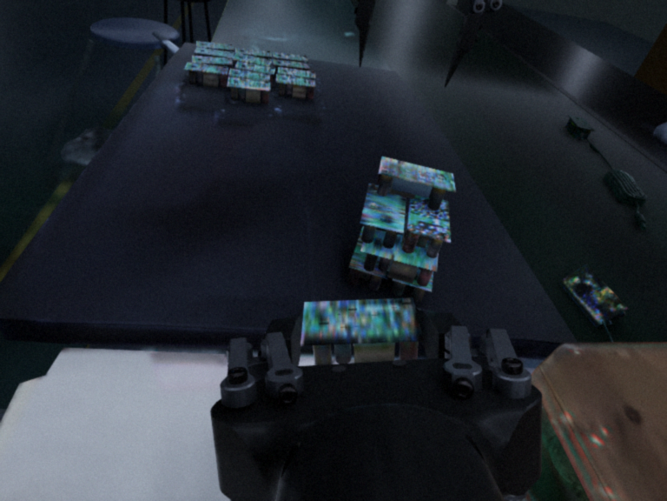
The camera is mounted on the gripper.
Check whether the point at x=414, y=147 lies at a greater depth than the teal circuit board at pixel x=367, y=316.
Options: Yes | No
Yes
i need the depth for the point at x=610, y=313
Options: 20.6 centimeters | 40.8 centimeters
40.8 centimeters
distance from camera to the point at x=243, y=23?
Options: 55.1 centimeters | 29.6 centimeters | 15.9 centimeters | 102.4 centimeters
102.4 centimeters
